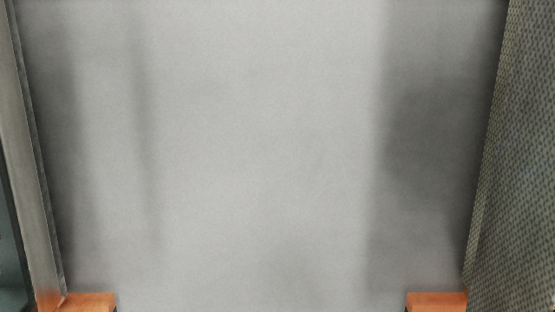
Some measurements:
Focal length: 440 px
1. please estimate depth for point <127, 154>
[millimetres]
340 millimetres
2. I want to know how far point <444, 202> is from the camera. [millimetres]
362 millimetres
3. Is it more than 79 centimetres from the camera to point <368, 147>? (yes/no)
No
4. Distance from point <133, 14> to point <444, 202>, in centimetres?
28.2 centimetres
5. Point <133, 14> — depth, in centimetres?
30.3 centimetres
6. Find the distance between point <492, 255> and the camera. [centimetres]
25.4 centimetres
